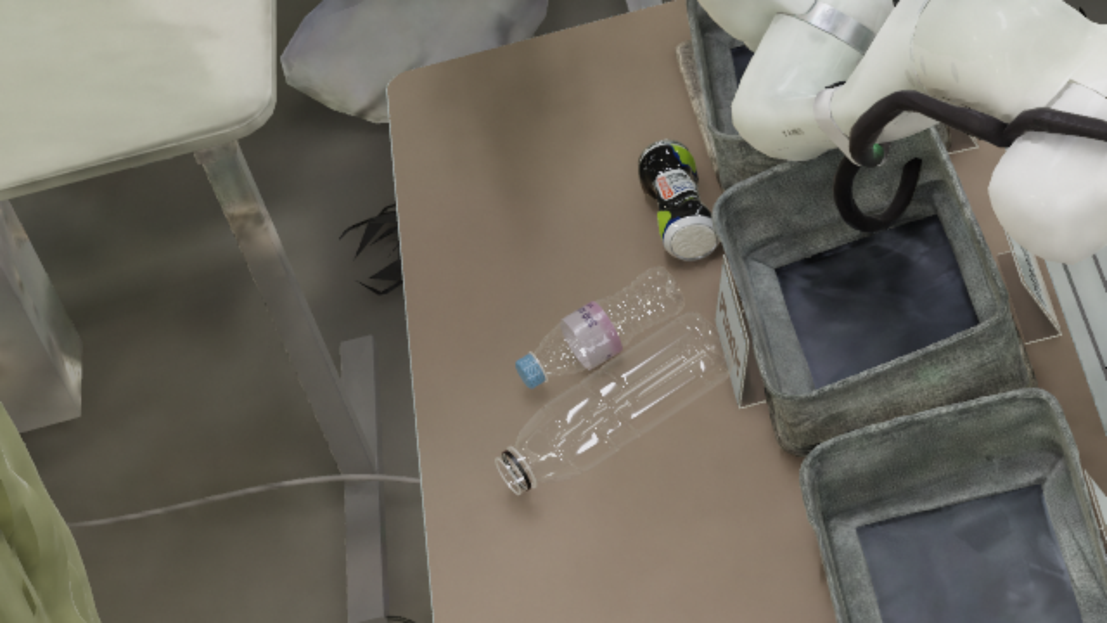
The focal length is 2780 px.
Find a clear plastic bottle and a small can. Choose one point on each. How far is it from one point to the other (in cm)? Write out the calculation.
Clear plastic bottle: pixel (583, 333), depth ≈ 256.1 cm
Small can: pixel (658, 180), depth ≈ 268.9 cm
Gap in the image plane ≈ 16.4 cm
Depth gap = 268.9 − 256.1 = 12.8 cm
Total distance = √(gap in the image plane² + depth gap²) = √(16.4² + 12.8²) = 20.8 cm
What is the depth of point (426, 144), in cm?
289.8
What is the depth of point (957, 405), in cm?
232.7
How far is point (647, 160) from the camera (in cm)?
271.2
